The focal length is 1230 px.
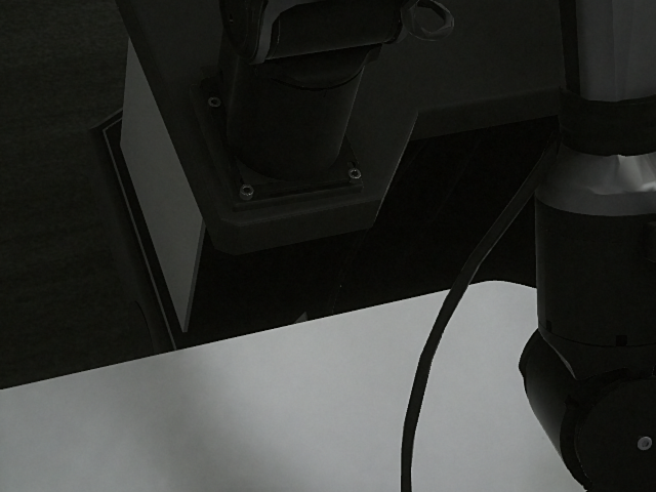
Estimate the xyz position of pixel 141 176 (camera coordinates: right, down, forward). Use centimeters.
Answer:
(-22.4, -8.3, 148.4)

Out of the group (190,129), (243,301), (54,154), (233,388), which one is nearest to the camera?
(233,388)

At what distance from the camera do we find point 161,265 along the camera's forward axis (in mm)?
1467

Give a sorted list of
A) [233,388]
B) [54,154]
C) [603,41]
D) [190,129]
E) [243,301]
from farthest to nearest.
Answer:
[54,154]
[243,301]
[190,129]
[233,388]
[603,41]

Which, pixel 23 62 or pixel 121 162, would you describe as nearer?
pixel 121 162

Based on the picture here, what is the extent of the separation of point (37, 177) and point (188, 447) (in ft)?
3.629

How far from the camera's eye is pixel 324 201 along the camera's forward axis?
30.10 inches

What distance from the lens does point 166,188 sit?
137.6 cm

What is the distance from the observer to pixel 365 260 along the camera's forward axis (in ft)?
3.979

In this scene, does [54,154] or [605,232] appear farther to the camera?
[54,154]

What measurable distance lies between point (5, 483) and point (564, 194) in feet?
1.167

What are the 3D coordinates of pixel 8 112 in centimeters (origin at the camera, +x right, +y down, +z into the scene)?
(-45.7, -19.2, 176.8)

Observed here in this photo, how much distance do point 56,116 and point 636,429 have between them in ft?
4.768

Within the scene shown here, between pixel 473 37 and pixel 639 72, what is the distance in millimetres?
476

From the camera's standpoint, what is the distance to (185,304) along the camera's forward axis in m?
1.389

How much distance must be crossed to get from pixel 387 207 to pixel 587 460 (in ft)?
2.354

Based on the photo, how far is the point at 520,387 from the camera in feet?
2.405

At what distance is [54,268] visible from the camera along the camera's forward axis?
5.324 ft

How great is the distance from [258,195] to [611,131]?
0.353 meters

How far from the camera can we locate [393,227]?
46.45 inches

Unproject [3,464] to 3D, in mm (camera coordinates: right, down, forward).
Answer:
(-169, 114, 643)

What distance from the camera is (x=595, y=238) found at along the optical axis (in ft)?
1.386
